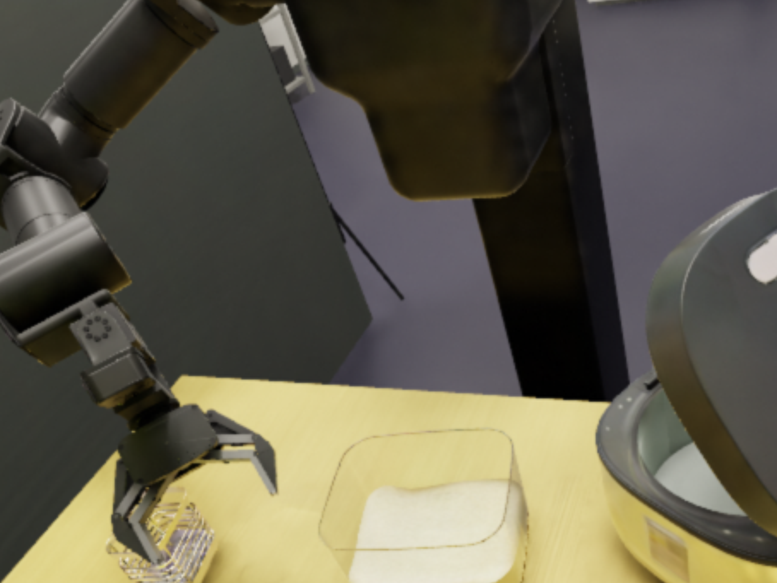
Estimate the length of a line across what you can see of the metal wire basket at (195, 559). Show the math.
True size ≈ 11.5 cm
Edge pixels: (131, 582), (207, 521)
Size in pixels = √((207 − 131)² + (582 − 521)²) = 97 px
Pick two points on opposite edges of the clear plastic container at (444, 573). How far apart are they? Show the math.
True size ≈ 22.8 cm
Edge pixels: (320, 518), (528, 518)
Size in pixels = 528 − 320 = 208 px
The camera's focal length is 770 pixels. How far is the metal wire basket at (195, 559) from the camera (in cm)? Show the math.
Depth = focal length × true size / size in pixels = 770 × 11.5 / 97 = 91.3 cm
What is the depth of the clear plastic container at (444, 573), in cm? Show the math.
Depth = focal length × true size / size in pixels = 770 × 22.8 / 208 = 84.4 cm
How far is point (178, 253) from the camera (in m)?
1.878
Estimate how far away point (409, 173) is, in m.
0.904
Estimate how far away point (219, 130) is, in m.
1.985
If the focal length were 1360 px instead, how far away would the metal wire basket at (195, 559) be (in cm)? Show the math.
Depth = focal length × true size / size in pixels = 1360 × 11.5 / 97 = 161.2 cm
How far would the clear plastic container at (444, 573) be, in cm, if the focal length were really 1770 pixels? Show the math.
Depth = focal length × true size / size in pixels = 1770 × 22.8 / 208 = 194.0 cm
